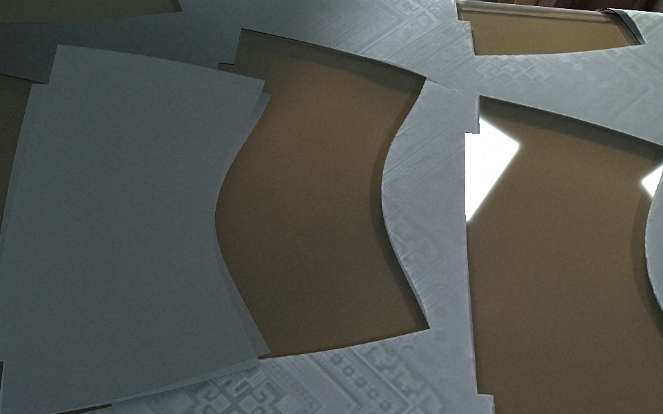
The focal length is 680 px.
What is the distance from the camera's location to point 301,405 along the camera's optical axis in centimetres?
43.9

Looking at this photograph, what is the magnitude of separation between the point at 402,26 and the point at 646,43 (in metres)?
0.227

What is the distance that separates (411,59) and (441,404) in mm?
287

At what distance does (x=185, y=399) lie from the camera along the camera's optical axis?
0.436 meters

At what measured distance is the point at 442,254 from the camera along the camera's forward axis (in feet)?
1.615

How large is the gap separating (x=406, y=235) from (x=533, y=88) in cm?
18.5

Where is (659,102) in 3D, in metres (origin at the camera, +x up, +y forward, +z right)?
(0.091, 0.573, 0.285)

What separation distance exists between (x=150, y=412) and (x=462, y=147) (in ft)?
0.985

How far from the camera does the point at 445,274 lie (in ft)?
1.592

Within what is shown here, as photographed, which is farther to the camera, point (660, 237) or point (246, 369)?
point (660, 237)

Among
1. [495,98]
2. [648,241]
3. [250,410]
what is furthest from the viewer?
[495,98]

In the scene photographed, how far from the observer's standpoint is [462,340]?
46.4 centimetres

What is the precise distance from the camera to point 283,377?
1.464ft

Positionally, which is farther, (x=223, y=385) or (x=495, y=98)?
(x=495, y=98)

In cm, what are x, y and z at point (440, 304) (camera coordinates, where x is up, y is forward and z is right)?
(-6.9, 47.5, 7.7)

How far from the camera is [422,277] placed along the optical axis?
0.483 metres

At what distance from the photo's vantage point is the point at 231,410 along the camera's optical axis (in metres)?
0.435
